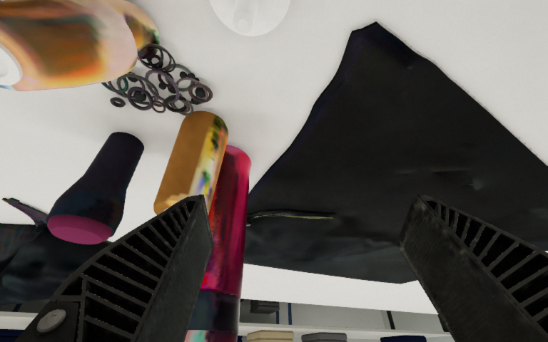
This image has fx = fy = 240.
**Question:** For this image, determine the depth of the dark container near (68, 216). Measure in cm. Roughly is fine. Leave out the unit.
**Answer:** 20

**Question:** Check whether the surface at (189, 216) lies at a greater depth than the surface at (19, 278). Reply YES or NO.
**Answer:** NO.

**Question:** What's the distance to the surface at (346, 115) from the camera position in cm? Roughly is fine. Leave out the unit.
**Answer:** 25

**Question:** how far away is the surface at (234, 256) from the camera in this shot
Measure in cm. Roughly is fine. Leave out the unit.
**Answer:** 22

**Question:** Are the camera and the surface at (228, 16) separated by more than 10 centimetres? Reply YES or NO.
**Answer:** YES.

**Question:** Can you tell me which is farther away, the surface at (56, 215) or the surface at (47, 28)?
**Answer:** surface at (56, 215)

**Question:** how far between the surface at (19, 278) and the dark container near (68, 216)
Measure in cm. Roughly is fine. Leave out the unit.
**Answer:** 42

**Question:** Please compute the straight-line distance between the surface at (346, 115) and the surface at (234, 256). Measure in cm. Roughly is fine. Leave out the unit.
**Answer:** 18

